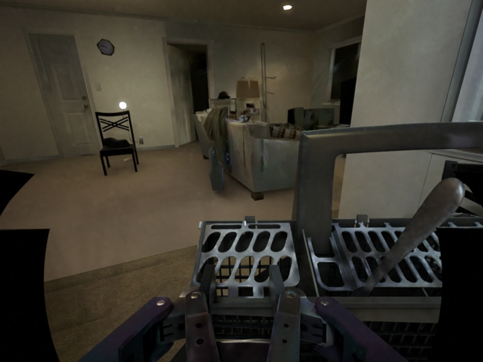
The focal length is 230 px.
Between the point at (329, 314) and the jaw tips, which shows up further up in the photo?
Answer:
The jaw tips are further up in the photo.
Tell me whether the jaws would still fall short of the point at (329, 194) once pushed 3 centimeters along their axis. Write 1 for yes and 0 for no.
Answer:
1
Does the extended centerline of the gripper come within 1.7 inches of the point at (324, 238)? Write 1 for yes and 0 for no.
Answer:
0
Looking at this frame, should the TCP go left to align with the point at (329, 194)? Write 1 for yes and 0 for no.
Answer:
0
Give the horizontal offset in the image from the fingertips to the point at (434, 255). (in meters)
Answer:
Around 0.165 meters right.
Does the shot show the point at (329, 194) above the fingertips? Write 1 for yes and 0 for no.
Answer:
1.
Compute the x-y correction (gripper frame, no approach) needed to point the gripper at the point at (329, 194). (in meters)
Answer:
You'd move 0.083 meters right and 0.057 meters up.
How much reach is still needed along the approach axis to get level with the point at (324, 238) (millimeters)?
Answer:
44 millimeters from the fingertips.
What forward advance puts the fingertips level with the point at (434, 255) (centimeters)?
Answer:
Still 1.7 centimeters.
